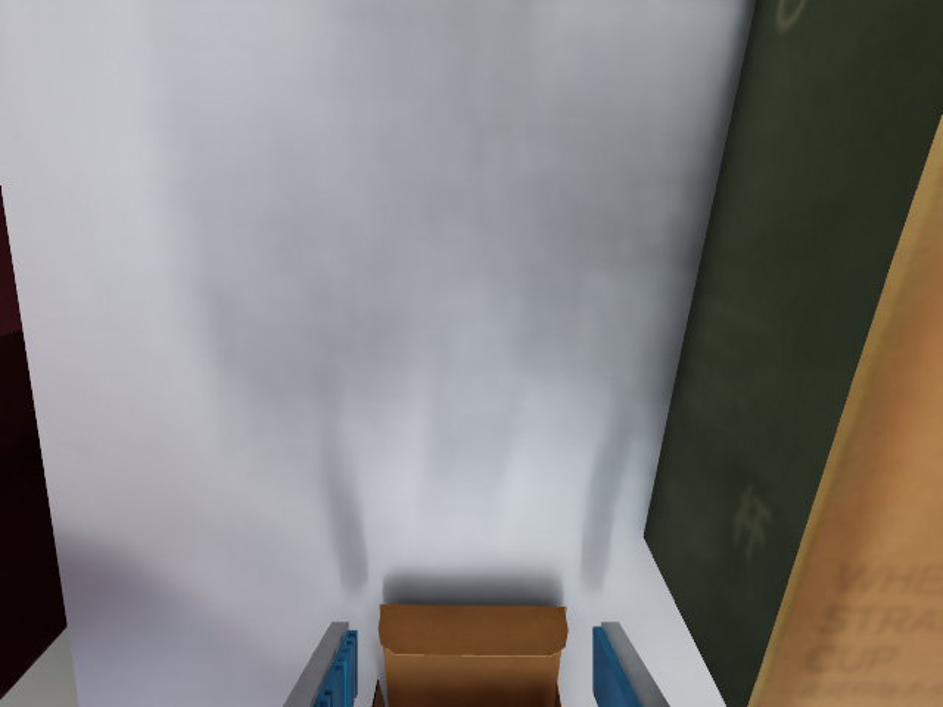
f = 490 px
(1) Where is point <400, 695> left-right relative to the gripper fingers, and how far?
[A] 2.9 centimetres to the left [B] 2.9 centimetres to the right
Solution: A
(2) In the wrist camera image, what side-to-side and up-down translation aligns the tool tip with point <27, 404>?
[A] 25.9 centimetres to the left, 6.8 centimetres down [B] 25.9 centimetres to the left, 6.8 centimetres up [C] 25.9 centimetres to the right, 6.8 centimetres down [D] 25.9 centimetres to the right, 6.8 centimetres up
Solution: B
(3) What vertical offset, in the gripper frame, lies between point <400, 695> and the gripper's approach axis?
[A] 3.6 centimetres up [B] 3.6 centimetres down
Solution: B
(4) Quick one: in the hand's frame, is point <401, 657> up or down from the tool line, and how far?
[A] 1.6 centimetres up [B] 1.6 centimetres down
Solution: B
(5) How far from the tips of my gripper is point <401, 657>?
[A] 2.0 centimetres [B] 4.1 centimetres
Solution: B
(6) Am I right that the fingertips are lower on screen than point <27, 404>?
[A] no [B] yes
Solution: B
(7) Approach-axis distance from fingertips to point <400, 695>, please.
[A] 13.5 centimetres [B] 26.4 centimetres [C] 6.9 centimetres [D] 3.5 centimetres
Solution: D
